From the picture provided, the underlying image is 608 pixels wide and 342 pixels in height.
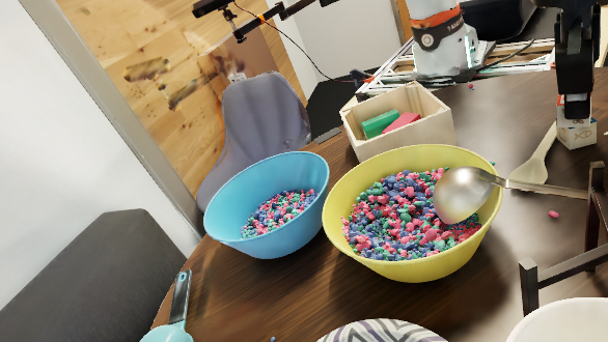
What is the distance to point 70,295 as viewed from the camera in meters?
1.192

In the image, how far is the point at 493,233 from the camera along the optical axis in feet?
1.196

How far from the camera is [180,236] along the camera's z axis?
6.482 ft

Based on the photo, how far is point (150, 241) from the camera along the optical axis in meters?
1.472

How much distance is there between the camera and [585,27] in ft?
1.033

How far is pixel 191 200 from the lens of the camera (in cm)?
208.0

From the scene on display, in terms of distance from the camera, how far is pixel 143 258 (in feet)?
4.676

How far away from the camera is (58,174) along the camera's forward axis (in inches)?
57.73

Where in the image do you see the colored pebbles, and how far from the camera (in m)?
[410,220], 0.391 m

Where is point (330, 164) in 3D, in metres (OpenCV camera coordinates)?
(0.043, -0.011, 0.596)

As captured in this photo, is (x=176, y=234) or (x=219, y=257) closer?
(x=219, y=257)

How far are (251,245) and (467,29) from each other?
0.814 m

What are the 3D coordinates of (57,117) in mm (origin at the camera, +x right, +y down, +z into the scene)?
(-988, -214, 1492)

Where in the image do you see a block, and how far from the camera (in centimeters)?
(577, 122), 39.3 centimeters

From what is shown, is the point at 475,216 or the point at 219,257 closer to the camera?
the point at 475,216

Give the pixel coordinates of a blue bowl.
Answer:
[303,167]

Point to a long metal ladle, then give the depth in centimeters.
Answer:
(462, 202), 32.2 centimeters

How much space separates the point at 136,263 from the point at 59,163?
0.516 m

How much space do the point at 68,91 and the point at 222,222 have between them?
4.656ft

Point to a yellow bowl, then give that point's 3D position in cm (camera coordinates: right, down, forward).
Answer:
(421, 273), at (10.3, 8.9, 31.7)

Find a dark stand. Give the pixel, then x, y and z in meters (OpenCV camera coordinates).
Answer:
[529, 293], at (0.134, 0.073, 0.215)

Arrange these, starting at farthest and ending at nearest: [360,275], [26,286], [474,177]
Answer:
[26,286] → [360,275] → [474,177]

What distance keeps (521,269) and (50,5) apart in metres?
1.903
